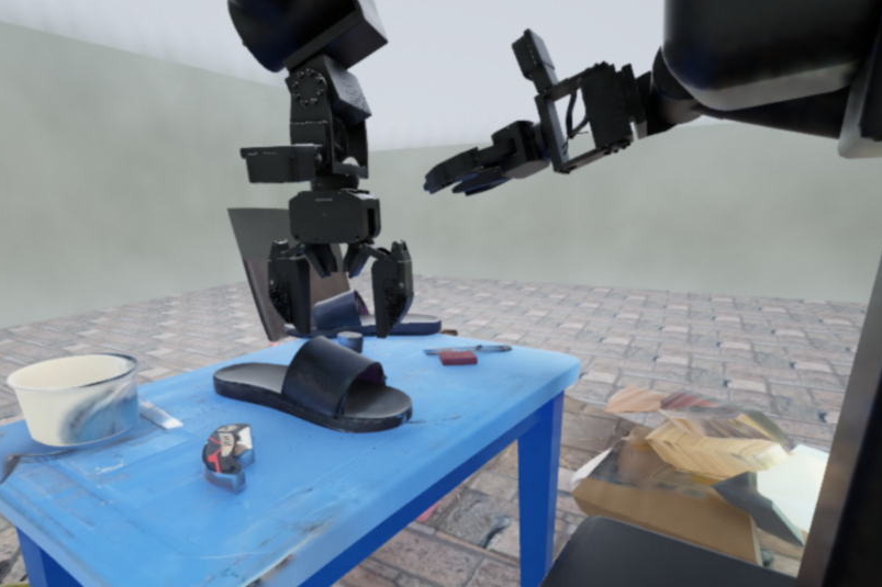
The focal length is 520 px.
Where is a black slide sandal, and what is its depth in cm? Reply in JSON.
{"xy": [320, 388], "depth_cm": 54.7}
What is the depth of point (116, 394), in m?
0.53
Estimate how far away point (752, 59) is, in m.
0.31
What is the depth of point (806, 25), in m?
0.29
